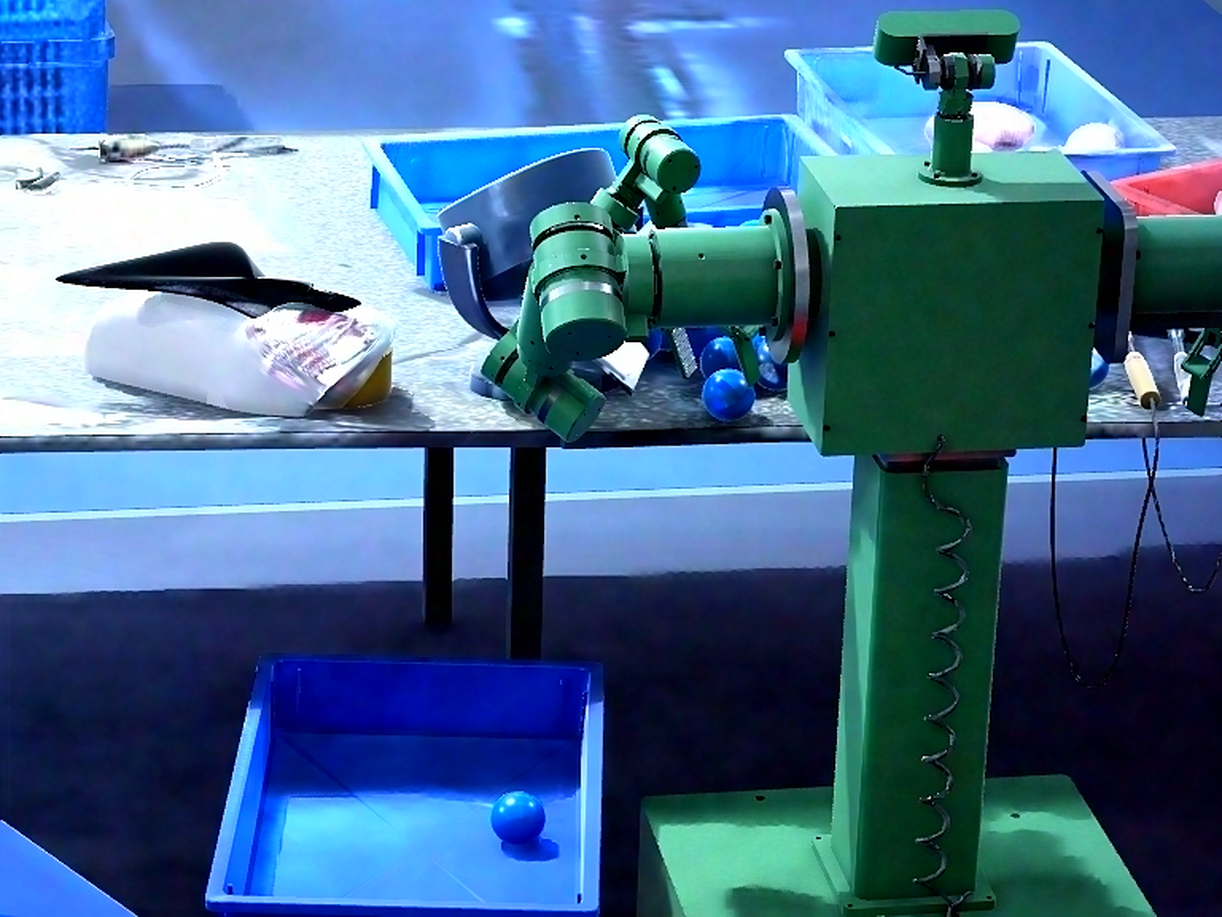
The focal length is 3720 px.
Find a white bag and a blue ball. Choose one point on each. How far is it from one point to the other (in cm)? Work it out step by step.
White bag: at (276, 362), depth ≈ 442.9 cm
Blue ball: at (516, 814), depth ≈ 427.9 cm
Offset in the image plane ≈ 59.9 cm
Depth offset = 442.9 − 427.9 = 15.0 cm
Distance = √(offset in the image plane² + depth offset²) = √(59.9² + 15.0²) = 61.7 cm
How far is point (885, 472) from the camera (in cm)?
407.0
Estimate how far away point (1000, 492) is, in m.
4.098
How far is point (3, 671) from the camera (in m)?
5.500
